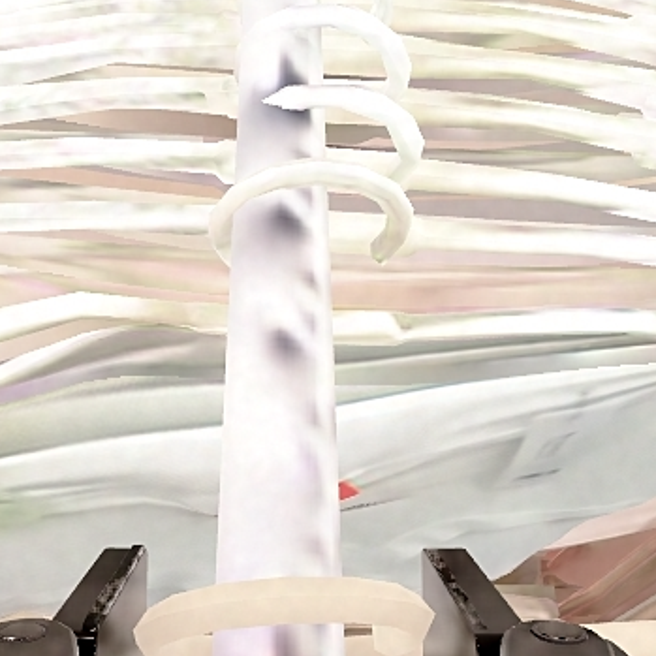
the white clothes rack at 288,527/the spot at 64,596 closer to camera: the white clothes rack at 288,527
nearer to lens (the spot at 260,70 / the spot at 85,23): the spot at 260,70
d_depth(the spot at 181,412, the spot at 249,576): 10.6 centimeters
farthest of the spot at 508,499 and the spot at 241,87: the spot at 508,499
distance the spot at 64,596 to the white clothes rack at 288,527: 23.1 centimeters
direct distance the spot at 241,87–the spot at 260,70: 0.6 centimeters
3D distance between the spot at 508,499 and the spot at 181,412: 14.2 centimeters
